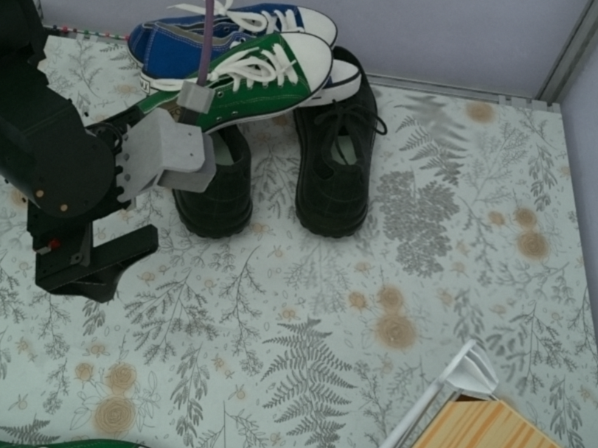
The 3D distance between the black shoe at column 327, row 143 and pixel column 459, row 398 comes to 44 centimetres.
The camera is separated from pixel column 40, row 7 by 214 centimetres.
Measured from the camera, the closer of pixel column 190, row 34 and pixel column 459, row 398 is pixel column 459, row 398.
